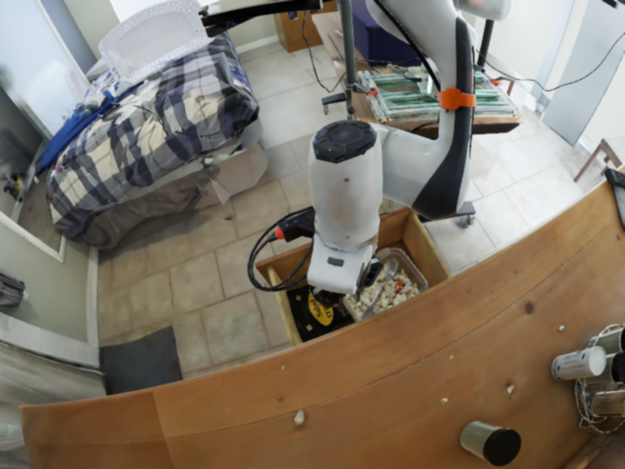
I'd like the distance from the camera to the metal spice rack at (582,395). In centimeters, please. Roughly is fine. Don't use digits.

Twenty-three centimetres

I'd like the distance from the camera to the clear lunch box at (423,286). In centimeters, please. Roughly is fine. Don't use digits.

Fifty-six centimetres

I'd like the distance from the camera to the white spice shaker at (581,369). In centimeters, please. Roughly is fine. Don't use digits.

Twenty-one centimetres

